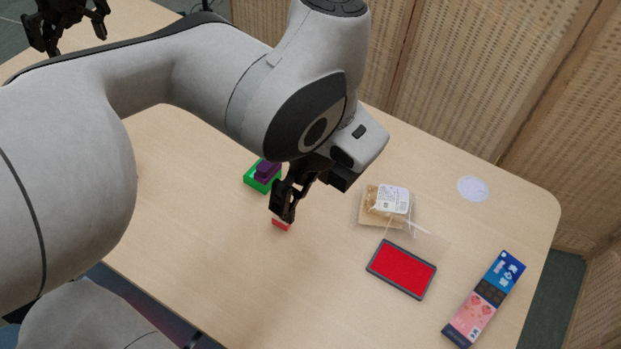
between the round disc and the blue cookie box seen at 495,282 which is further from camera The round disc
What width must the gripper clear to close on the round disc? Approx. 7.6cm
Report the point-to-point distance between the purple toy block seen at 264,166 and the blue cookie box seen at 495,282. Approx. 51.6cm
